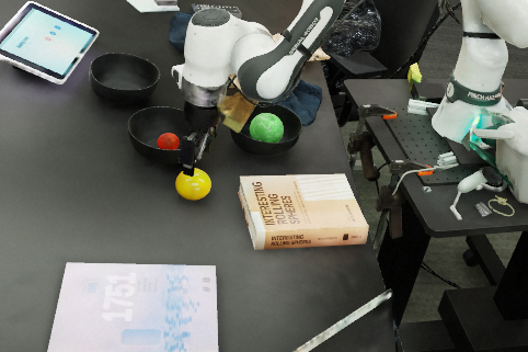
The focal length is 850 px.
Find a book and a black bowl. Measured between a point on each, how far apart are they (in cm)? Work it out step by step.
Book: pixel (313, 205), depth ≈ 183.2 cm
Black bowl: pixel (117, 75), depth ≈ 209.7 cm
Offset across the image ≈ 59.8 cm
Depth offset = 209.7 − 183.2 = 26.5 cm
Distance = √(offset across the image² + depth offset²) = √(59.8² + 26.5²) = 65.4 cm
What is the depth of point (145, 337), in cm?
149.5
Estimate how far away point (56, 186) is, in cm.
176.2
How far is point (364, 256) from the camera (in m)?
1.807
